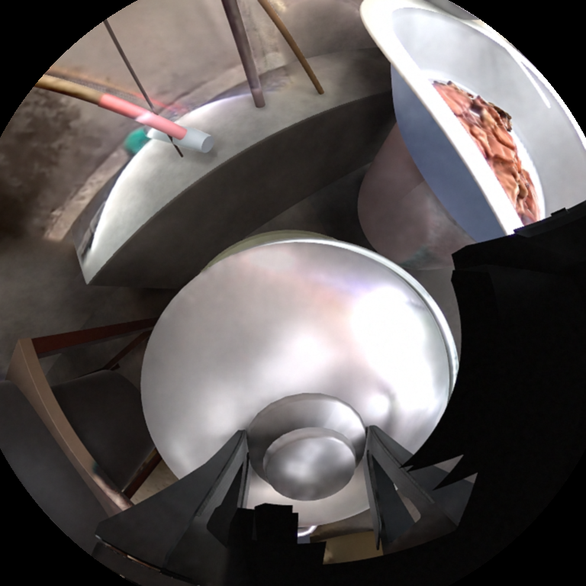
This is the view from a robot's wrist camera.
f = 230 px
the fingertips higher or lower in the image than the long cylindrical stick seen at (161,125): lower
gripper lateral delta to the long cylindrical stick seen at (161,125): left by 8.4 inches
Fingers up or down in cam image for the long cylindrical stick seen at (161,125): up
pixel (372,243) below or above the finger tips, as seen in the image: above
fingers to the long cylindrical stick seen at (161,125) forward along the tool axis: 9.1 inches
